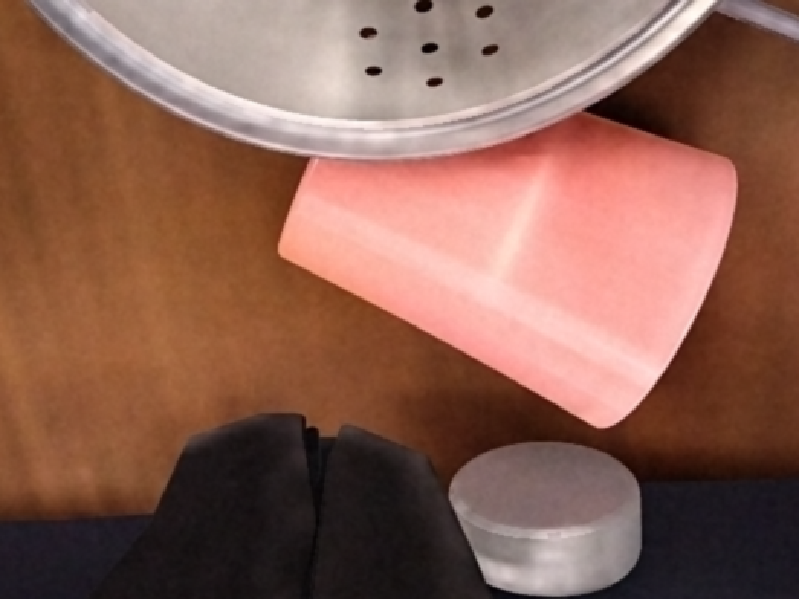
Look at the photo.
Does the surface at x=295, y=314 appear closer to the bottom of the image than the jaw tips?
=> No.
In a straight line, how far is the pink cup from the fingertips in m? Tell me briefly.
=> roughly 0.057m
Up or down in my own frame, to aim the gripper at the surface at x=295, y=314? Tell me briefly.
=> It's down.
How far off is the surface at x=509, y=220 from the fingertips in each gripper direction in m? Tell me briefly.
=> I'd say 0.022m right, 0.010m up and 0.051m forward.
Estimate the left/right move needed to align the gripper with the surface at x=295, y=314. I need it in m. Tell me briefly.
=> 0.007m left.
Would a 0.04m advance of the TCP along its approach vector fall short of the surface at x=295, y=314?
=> Yes.
